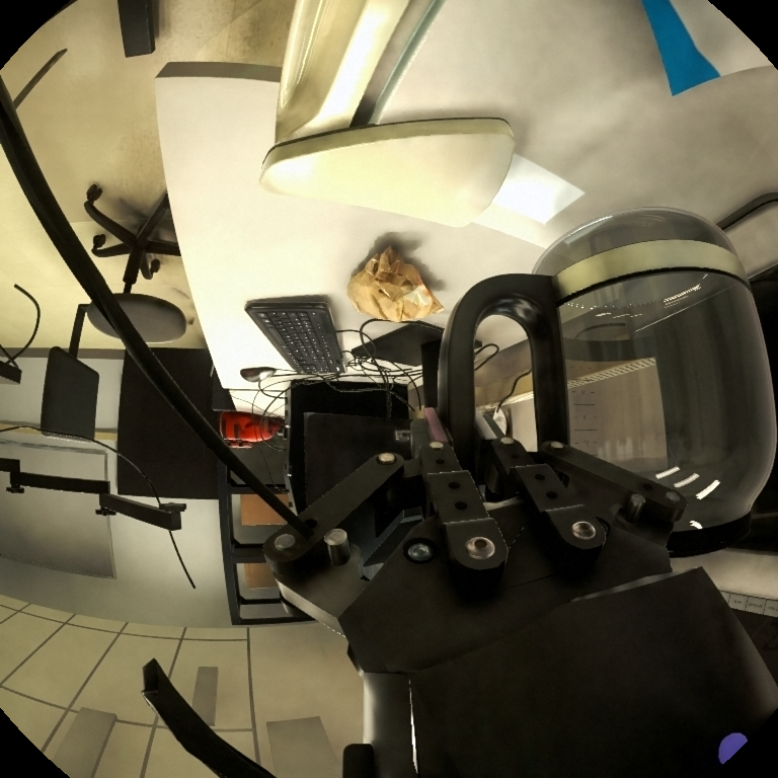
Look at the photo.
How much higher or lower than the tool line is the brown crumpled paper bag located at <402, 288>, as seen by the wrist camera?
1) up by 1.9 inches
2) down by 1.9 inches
1
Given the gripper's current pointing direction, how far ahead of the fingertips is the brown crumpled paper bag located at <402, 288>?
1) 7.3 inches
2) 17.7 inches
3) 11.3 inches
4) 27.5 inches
3
